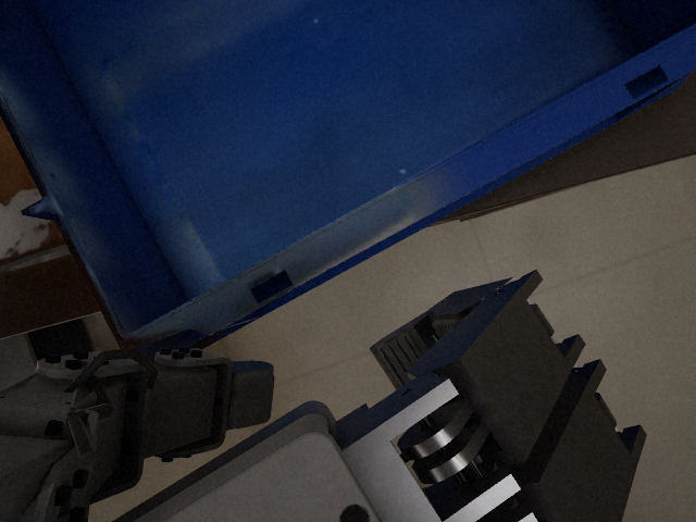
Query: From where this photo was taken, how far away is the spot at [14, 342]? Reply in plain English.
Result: I'd say 80.6 cm.
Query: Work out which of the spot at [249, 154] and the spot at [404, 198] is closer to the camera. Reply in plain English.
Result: The spot at [404, 198] is nearer.
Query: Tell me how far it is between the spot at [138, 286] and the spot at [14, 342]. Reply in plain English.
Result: Looks like 59.9 cm.
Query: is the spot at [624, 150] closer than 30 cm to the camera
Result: no
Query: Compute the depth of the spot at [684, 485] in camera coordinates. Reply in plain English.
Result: I'd estimate 121.8 cm.
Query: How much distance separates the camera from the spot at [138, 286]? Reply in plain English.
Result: Maybe 33.0 cm.
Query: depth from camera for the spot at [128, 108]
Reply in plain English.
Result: About 40.2 cm.
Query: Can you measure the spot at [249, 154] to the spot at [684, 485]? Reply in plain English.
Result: Close to 126.6 cm.
